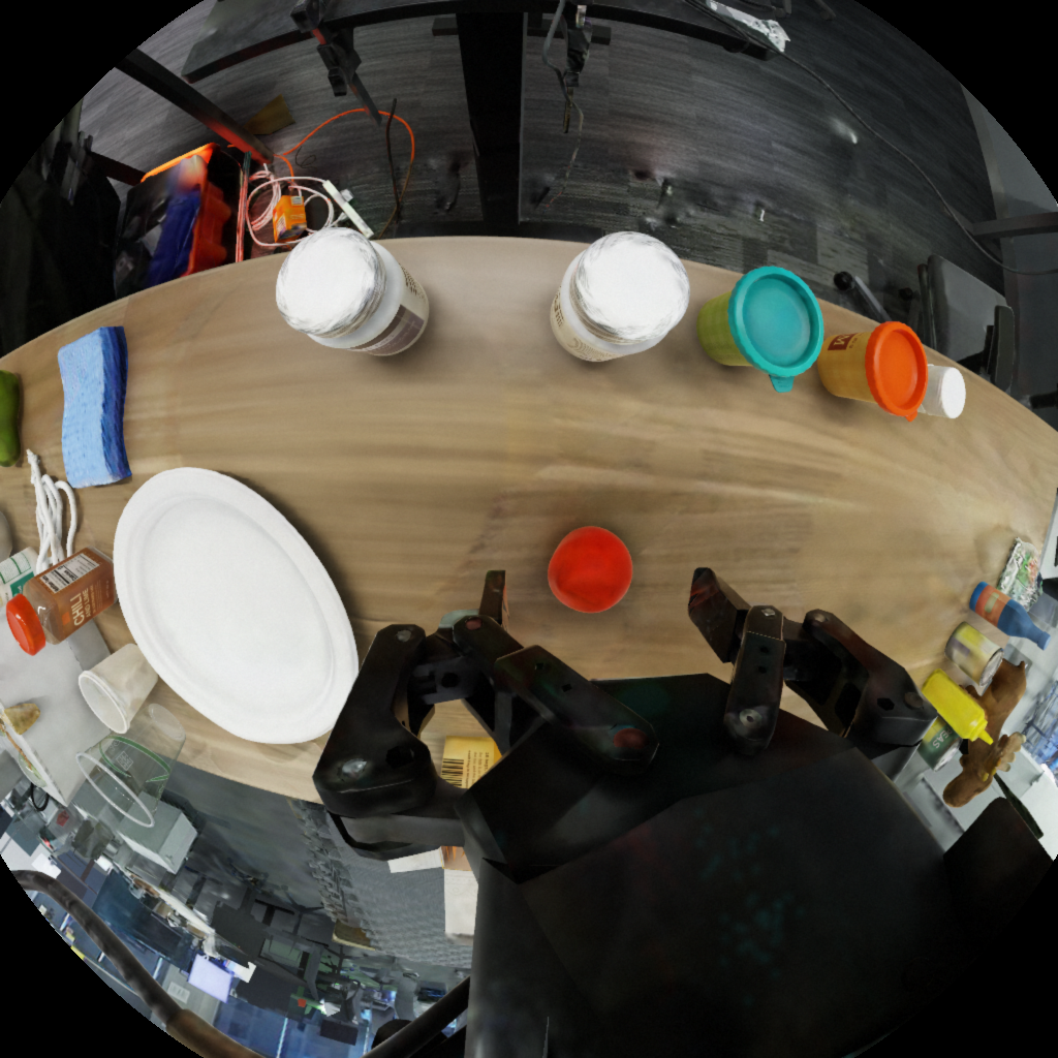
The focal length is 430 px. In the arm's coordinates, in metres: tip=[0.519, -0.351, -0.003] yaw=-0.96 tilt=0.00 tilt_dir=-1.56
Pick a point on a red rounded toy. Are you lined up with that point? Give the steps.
Red rounded toy: pixel (580, 577)
Where the gripper would land: (583, 547)
Error right in the image ≈ -0.001 m
Error up in the image ≈ -0.012 m
Image right, in the arm's axes = (cos(yaw), sin(yaw)) = (cos(-0.96), sin(-0.96)) = (0.574, -0.819)
Image up, in the arm's axes = (-sin(yaw), cos(yaw)) = (0.819, 0.574)
Move = error right · image right + error up · image up = -0.001 · (0.574, -0.819) + (-0.012) · (0.819, 0.574) = (-0.010, -0.006) m
Goal = tip + move = (0.519, -0.351) + (-0.010, -0.006) = (0.509, -0.357) m
Length of the move = √((-0.010)² + (-0.006)²) = 0.012 m
Lined up (within 0.02 m)? 0.012 < 0.02, so yes
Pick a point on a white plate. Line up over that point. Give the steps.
White plate: pixel (281, 629)
Where the gripper would land: (583, 547)
Error right in the image ≈ -0.192 m
Error up in the image ≈ -0.078 m
Image right, in the arm's axes = (cos(yaw), sin(yaw)) = (cos(-0.96), sin(-0.96)) = (0.574, -0.819)
Image up, in the arm's axes = (-sin(yaw), cos(yaw)) = (0.819, 0.574)
Move = error right · image right + error up · image up = -0.192 · (0.574, -0.819) + (-0.078) · (0.819, 0.574) = (-0.174, 0.112) m
Goal = tip + move = (0.519, -0.351) + (-0.174, 0.112) = (0.345, -0.239) m
Length of the move = √((-0.174)² + 0.112²) = 0.207 m
Already lined up (within 0.02 m)? 0.207 ≥ 0.02, so no
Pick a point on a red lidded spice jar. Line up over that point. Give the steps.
Red lidded spice jar: pixel (86, 592)
Where the gripper would land: (583, 547)
Error right in the image ≈ -0.367 m
Error up in the image ≈ -0.048 m
Image right, in the arm's axes = (cos(yaw), sin(yaw)) = (cos(-0.96), sin(-0.96)) = (0.574, -0.819)
Image up, in the arm's axes = (-sin(yaw), cos(yaw)) = (0.819, 0.574)
Move = error right · image right + error up · image up = -0.367 · (0.574, -0.819) + (-0.048) · (0.819, 0.574) = (-0.250, 0.273) m
Goal = tip + move = (0.519, -0.351) + (-0.250, 0.273) = (0.269, -0.078) m
Length of the move = √((-0.250)² + 0.273²) = 0.370 m
Already lined up (within 0.02 m)? 0.370 ≥ 0.02, so no
